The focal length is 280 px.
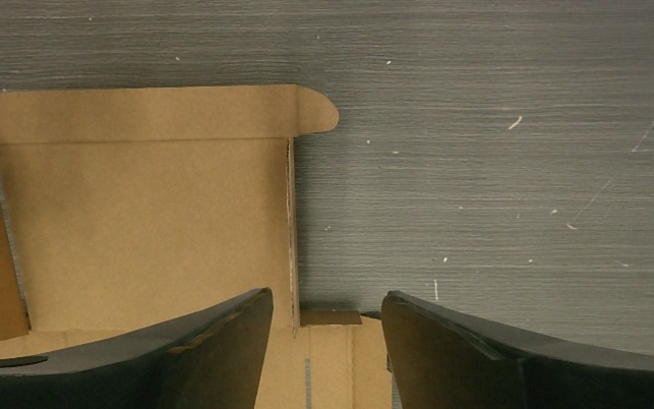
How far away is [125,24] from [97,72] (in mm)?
41

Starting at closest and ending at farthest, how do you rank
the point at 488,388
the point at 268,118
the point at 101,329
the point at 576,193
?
the point at 488,388, the point at 268,118, the point at 101,329, the point at 576,193

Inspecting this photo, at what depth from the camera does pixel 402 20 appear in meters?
0.203

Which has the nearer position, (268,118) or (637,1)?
(268,118)

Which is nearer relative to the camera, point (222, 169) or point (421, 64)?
point (222, 169)

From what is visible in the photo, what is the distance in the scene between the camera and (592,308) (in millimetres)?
223

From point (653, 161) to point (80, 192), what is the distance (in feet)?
1.306

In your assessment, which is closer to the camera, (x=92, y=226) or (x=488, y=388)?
(x=488, y=388)

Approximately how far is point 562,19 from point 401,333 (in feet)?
0.823

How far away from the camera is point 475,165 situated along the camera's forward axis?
212 millimetres

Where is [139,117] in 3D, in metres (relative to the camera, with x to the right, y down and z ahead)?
(-0.115, -0.053, 0.169)

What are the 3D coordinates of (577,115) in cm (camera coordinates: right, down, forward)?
(18.0, -6.4, 20.9)

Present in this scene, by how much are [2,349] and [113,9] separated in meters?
0.277

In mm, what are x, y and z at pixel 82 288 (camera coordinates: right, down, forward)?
(-167, 57, 186)

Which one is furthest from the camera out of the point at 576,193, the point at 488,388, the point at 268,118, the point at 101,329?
the point at 576,193

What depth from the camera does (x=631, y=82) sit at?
0.678 ft

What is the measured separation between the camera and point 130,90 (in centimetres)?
16.5

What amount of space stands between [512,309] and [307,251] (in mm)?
166

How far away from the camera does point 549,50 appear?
0.205 metres

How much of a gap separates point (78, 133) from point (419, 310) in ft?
0.704

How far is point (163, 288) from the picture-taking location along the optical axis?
18.7 centimetres

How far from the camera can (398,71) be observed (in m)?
0.206

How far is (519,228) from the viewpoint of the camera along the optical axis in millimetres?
217
